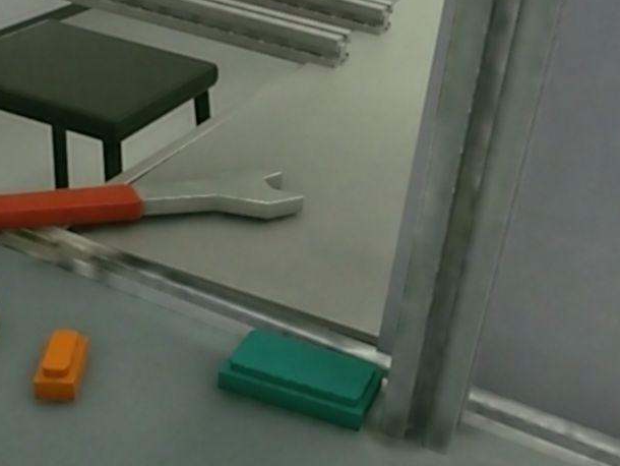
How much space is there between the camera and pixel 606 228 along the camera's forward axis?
331 mm

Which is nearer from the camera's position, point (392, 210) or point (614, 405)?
point (614, 405)

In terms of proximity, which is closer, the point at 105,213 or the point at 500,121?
the point at 500,121

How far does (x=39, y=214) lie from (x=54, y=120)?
100.4cm

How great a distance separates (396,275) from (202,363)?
94 mm

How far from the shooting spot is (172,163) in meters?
0.564

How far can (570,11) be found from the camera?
30.5 cm

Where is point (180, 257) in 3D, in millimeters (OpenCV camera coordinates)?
(-69, 14, 470)

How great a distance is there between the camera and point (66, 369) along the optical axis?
35.5 cm

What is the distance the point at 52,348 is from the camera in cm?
36.3

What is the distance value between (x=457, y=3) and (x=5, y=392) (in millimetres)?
235

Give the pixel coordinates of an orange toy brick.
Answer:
(49,383)

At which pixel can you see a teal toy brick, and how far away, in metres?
[260, 356], 0.369 metres

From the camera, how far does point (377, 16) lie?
823 mm

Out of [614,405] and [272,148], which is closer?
[614,405]

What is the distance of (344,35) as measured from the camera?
0.745 metres

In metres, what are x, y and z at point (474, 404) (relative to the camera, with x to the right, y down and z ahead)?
(0.073, 0.077, 0.383)

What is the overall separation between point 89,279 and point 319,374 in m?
0.140

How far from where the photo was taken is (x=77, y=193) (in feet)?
1.589

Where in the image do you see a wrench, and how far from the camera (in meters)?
[26,209], 0.463 meters
